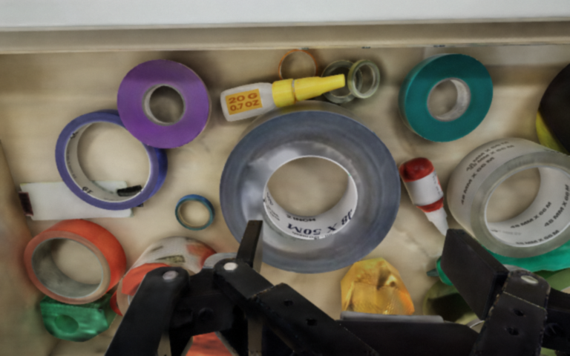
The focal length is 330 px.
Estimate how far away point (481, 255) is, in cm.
12.9
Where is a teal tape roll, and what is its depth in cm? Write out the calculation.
Location: (478, 104)
Edges: (445, 53), (445, 141)
Size in the image = 141 - 53 = 88 px
True size: about 7.2 cm
Distance from the camera = focal length * true size / size in the image = 330 * 7.2 / 88 = 27.0 cm
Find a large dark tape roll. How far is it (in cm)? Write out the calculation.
Location: (372, 213)
Edges: (241, 133), (379, 244)
Size in the image = sqrt((379 - 241)^2 + (244 - 133)^2) = 177 px
True size: about 15.3 cm
Distance from the camera = focal length * true size / size in the image = 330 * 15.3 / 177 = 28.5 cm
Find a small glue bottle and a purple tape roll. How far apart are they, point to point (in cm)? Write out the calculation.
Small glue bottle: at (423, 188), depth: about 29.0 cm
Purple tape roll: at (140, 75), depth: about 26.5 cm
Gap in the image plane: about 25.4 cm
Depth gap = 29.0 - 26.5 = 2.5 cm
Straight-line distance = sqrt(gap in the image plane^2 + depth gap^2) = sqrt(25.4^2 + 2.5^2) = 25.5 cm
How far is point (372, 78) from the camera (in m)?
0.288
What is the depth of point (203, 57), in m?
0.285
